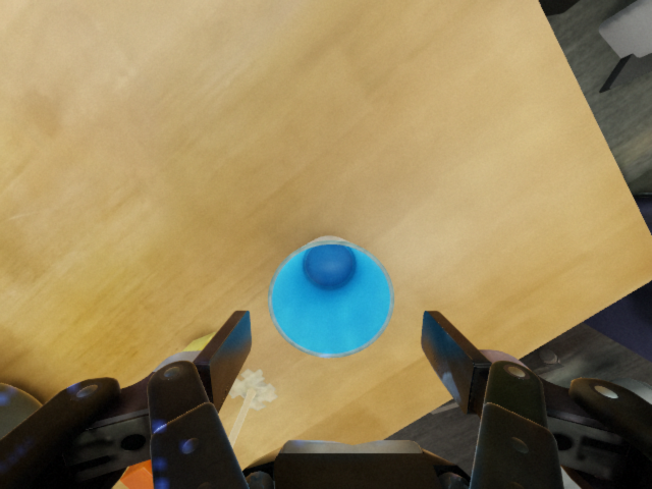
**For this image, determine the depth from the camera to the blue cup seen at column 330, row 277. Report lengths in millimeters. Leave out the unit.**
217

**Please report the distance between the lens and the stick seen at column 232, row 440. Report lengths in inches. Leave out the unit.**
7.8

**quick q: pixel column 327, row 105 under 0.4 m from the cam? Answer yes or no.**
yes

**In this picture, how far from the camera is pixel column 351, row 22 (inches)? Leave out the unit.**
7.0

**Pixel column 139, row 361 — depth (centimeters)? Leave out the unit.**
23.9

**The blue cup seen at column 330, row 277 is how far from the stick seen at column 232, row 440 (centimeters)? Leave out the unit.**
17.0

